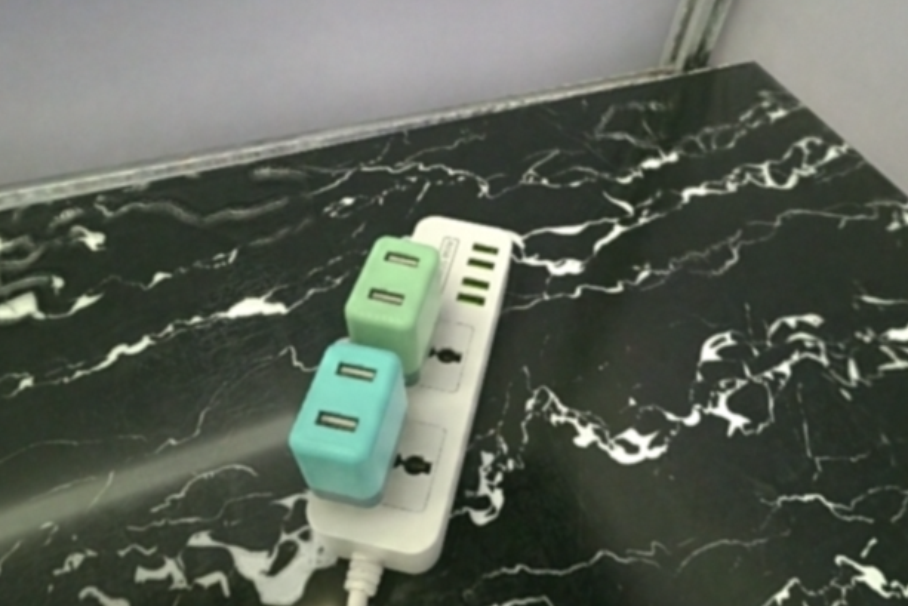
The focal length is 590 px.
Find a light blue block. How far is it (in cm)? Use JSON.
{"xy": [345, 421], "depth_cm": 18.2}
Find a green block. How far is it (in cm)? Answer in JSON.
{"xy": [403, 319], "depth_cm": 20.4}
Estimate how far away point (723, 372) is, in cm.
29.4
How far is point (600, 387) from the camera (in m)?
0.283
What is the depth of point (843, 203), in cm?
37.7
